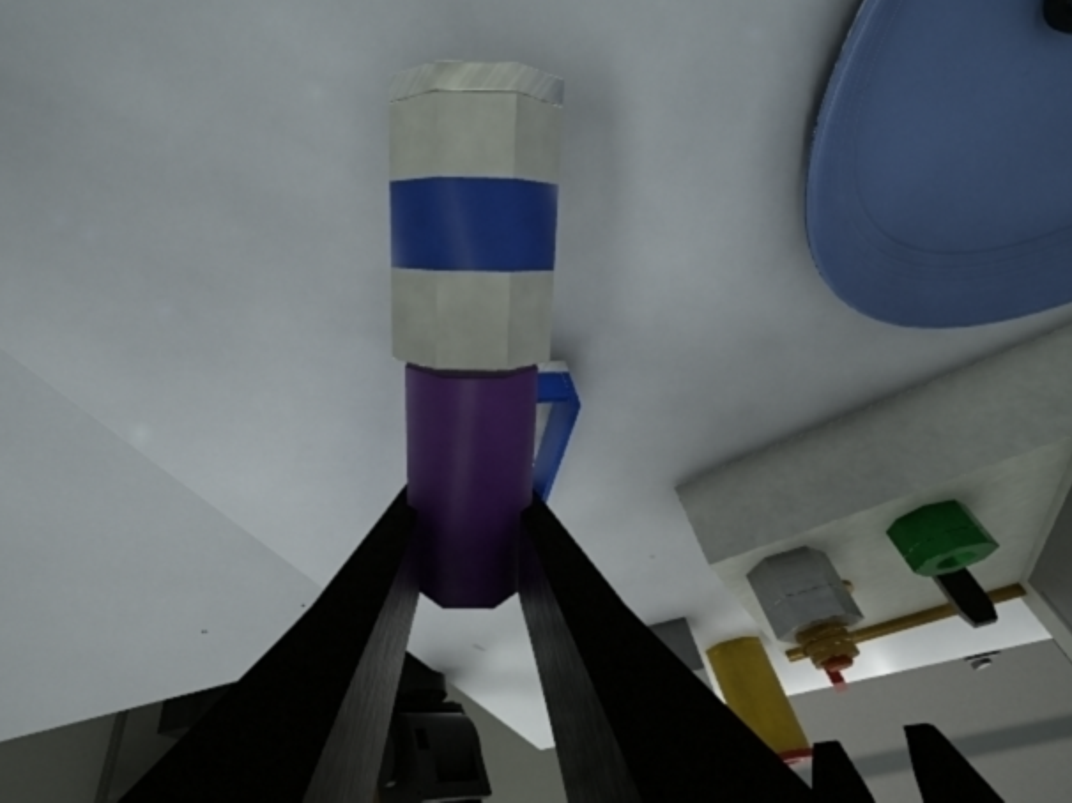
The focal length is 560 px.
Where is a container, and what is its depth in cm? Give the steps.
Location: (459, 220)
Opposite edges: (476, 62), (476, 370)
Apparent size = 370 - 62 = 308 px
True size: about 4.6 cm
Depth = focal length * true size / apparent size = 560 * 4.6 / 308 = 8.4 cm
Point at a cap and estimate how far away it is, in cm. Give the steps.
Location: (467, 531)
Opposite edges: (406, 485), (532, 487)
Apparent size = sqrt((532 - 406)^2 + (487 - 485)^2) = 126 px
True size: about 2.4 cm
Depth = focal length * true size / apparent size = 560 * 2.4 / 126 = 10.7 cm
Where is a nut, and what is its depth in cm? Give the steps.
Location: (950, 526)
Opposite edges: (920, 507), (962, 567)
Apparent size = sqrt((962 - 920)^2 + (567 - 507)^2) = 73 px
True size: about 3.5 cm
Depth = focal length * true size / apparent size = 560 * 3.5 / 73 = 26.8 cm
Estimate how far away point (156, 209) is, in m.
0.154
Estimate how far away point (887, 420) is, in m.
0.264
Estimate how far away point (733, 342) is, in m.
0.227
